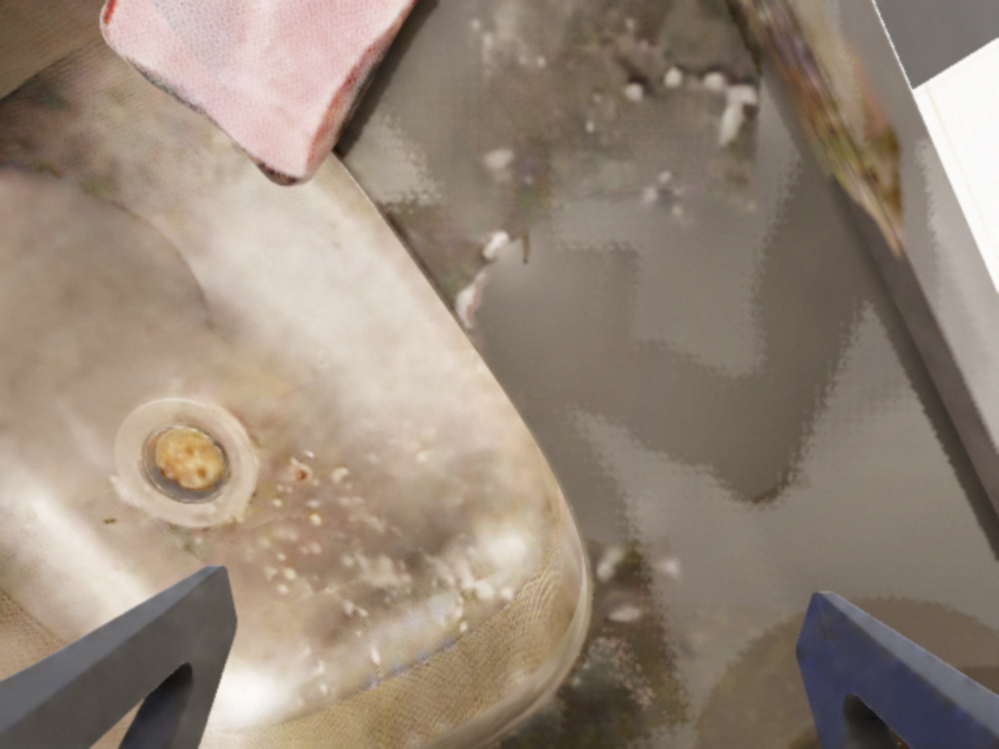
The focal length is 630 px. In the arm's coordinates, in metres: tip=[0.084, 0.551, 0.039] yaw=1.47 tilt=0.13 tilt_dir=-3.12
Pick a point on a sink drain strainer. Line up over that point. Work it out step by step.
Sink drain strainer: pixel (195, 451)
Where the gripper would land: (522, 371)
Offset right in the image ≈ -0.189 m
Offset up in the image ≈ -0.095 m
Image right, in the arm's axes = (cos(yaw), sin(yaw)) = (cos(1.47), sin(1.47)) = (0.101, 0.995)
Image up, in the arm's axes = (-sin(yaw), cos(yaw)) = (-0.995, 0.101)
Move = offset right × image right + offset up × image up = -0.189 × (0.101, 0.995) + (-0.095) × (-0.995, 0.101) = (0.075, -0.198) m
New position = tip + move = (0.084, 0.551) + (0.075, -0.198) = (0.159, 0.353) m
Length of the move = √(0.075² + (-0.198)²) = 0.212 m
Lined up to begin with (within 0.02 m)? 0.212 ≥ 0.02, so no
